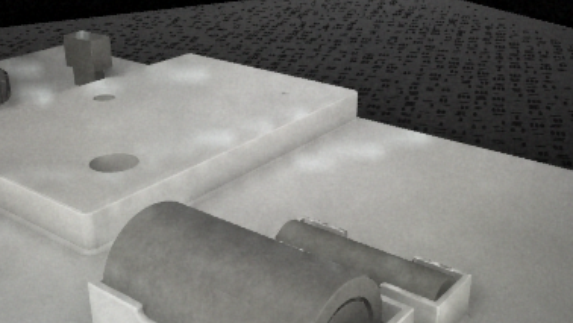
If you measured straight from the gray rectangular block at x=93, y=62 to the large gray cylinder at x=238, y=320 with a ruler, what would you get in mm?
244 mm
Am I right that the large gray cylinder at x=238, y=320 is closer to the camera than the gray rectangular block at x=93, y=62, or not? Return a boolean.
True
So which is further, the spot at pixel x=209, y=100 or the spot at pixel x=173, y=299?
The spot at pixel x=209, y=100
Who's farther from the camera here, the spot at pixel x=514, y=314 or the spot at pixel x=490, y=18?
The spot at pixel x=490, y=18
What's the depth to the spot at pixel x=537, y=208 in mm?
252 mm
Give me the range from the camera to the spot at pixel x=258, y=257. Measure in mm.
158 mm
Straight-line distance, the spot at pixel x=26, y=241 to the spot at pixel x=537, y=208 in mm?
168 mm
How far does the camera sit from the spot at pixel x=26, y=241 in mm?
231 mm
